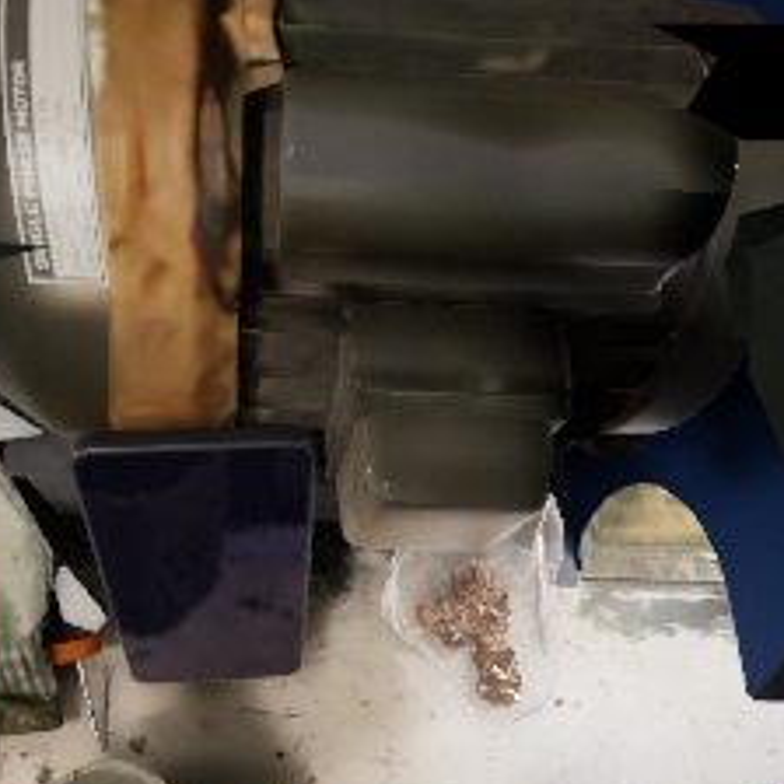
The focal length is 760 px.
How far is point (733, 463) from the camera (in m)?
0.266
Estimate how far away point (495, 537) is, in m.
0.239
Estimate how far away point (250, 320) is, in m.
0.218
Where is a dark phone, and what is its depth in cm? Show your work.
Position in the image: (215, 540)
Opposite edges: (94, 559), (311, 549)
Size in pixels = sqrt((311 - 94)**2 + (559 - 549)**2) = 217 px
Physical size ~ 8.1 cm
Depth = focal length * physical size / size in pixels = 760 * 8.1 / 217 = 28.4 cm
